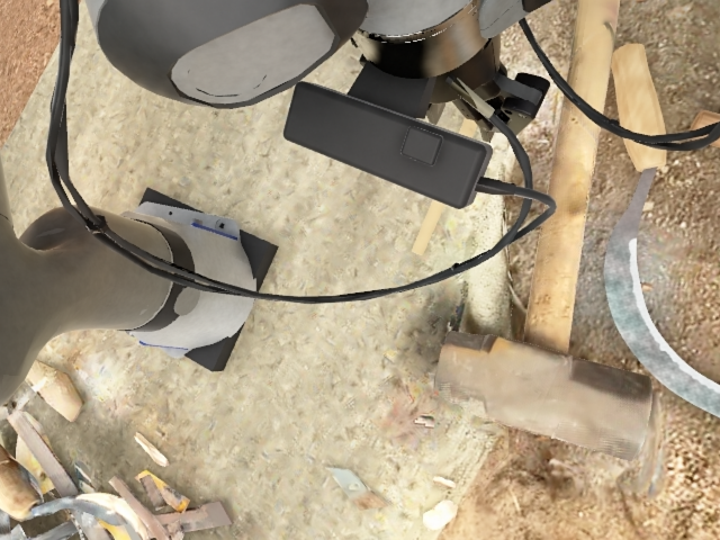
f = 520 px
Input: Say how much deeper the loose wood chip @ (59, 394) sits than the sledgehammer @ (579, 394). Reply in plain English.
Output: Depth-wise, the loose wood chip @ (59, 394) exceeds the sledgehammer @ (579, 394) by 23.8 centimetres.
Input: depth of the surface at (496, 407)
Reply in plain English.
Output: The camera depth at the surface at (496, 407) is 47.3 centimetres.
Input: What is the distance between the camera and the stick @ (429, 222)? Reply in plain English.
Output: The stick @ (429, 222) sits 58.0 centimetres from the camera.
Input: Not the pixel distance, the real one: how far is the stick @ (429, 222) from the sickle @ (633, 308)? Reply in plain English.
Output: In the real scene, the stick @ (429, 222) and the sickle @ (633, 308) are separated by 21.9 centimetres, point to point.
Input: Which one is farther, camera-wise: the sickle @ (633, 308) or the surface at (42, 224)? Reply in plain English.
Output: Of the two, the sickle @ (633, 308) and the surface at (42, 224), the farther is the sickle @ (633, 308).
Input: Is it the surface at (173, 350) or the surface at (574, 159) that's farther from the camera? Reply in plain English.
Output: For the surface at (173, 350) versus the surface at (574, 159), the deeper object is the surface at (173, 350).
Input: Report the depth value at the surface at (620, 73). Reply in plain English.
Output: The distance from the camera to the surface at (620, 73) is 52.9 centimetres.
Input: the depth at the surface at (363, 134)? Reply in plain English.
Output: Looking through the camera, the surface at (363, 134) is about 29.9 centimetres away.
